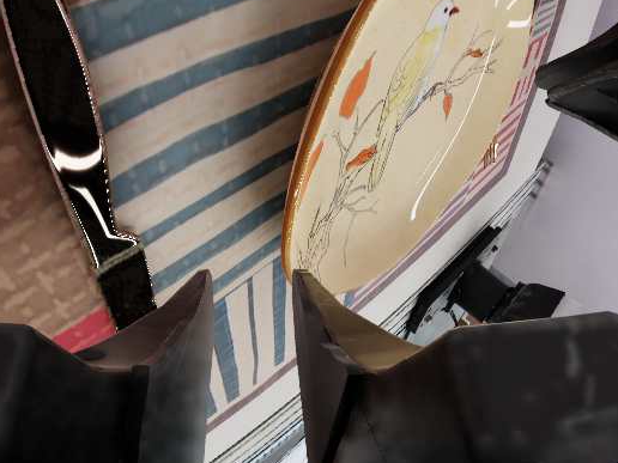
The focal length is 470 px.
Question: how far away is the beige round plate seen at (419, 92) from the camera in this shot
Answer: 22.3 cm.

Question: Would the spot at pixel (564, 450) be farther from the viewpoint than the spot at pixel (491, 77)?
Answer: No.

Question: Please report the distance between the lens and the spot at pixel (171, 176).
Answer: 15.0 cm.

